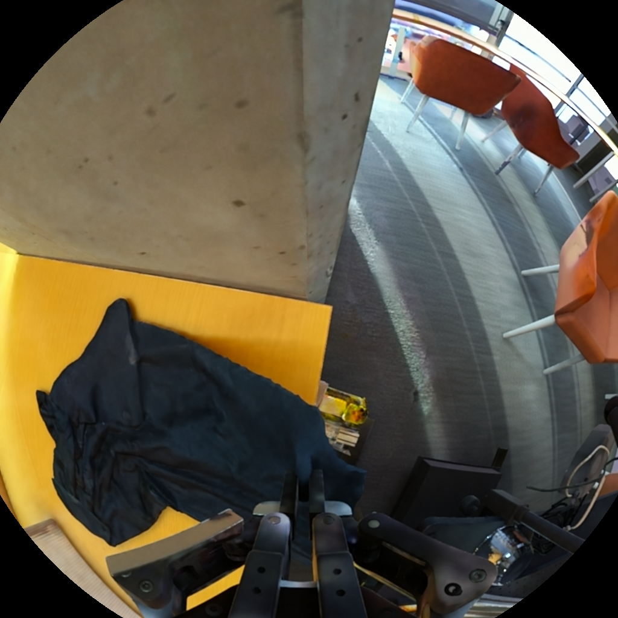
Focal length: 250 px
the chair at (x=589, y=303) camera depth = 23 inches
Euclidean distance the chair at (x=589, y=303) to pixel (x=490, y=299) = 21 inches
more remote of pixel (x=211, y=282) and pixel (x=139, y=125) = Pixel (x=211, y=282)
